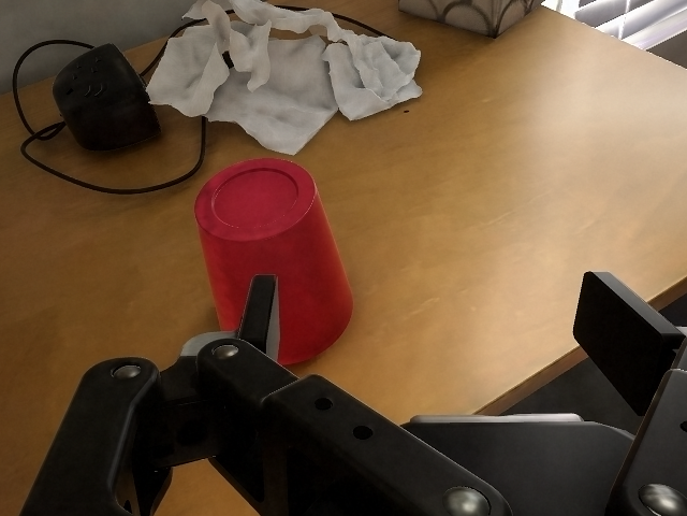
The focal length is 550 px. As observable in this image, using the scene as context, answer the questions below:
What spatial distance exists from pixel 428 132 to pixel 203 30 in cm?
22.2

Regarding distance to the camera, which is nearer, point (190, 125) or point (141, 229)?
point (141, 229)

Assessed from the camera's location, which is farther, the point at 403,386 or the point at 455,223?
the point at 455,223

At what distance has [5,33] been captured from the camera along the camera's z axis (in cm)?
51.9

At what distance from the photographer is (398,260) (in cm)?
32.7

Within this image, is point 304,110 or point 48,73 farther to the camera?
point 48,73

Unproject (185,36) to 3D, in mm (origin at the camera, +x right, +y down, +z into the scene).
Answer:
(-137, -192, 473)

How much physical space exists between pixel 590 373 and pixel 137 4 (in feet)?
1.890

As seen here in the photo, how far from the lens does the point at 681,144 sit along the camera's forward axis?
37.2 centimetres

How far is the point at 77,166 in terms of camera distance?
1.380ft

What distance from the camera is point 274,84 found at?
1.445 ft

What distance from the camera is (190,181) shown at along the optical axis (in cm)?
39.5

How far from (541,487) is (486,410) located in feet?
0.628

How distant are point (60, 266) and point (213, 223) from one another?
0.168 m

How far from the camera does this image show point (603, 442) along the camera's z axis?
0.298ft

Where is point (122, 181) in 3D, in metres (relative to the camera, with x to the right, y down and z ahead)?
(-0.163, -0.057, 0.403)

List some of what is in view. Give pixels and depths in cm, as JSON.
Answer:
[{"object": "black cable", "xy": [25, 55], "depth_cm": 47.2}, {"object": "white tissue", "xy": [267, 94], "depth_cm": 43.6}]

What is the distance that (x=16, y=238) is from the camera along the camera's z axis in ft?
1.220
